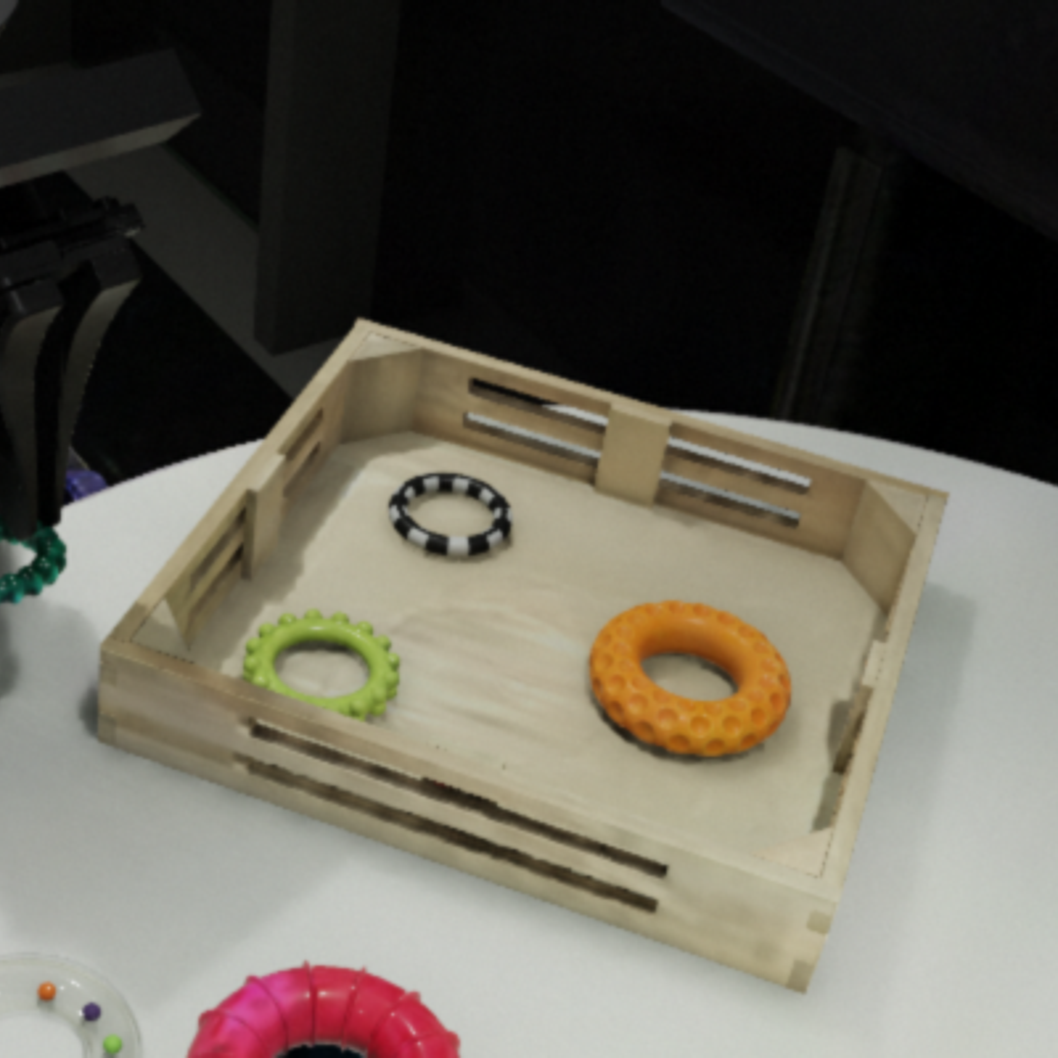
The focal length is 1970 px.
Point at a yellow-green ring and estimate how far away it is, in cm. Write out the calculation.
Location: (358, 644)
Edge pixels: (259, 635), (398, 683)
Size in the image = √((398 - 259)² + (683 - 635)²) = 147 px
Real size ≈ 6.6 cm
Depth = focal length × real size / size in the image = 1970 × 6.6 / 147 = 88.4 cm
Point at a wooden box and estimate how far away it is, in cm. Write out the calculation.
Location: (424, 776)
Edge pixels: (212, 506), (880, 745)
Size in the image = √((880 - 212)² + (745 - 506)²) = 709 px
Real size ≈ 30.1 cm
Depth = focal length × real size / size in the image = 1970 × 30.1 / 709 = 83.6 cm
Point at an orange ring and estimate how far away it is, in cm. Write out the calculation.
Location: (747, 654)
Edge pixels: (590, 678), (790, 678)
Size in the image = 790 - 590 = 200 px
Real size ≈ 8.8 cm
Depth = focal length × real size / size in the image = 1970 × 8.8 / 200 = 86.7 cm
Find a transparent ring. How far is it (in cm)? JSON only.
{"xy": [70, 995], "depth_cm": 69.1}
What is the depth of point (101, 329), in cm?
74.0
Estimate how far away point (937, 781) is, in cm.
85.3
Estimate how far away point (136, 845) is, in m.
0.777
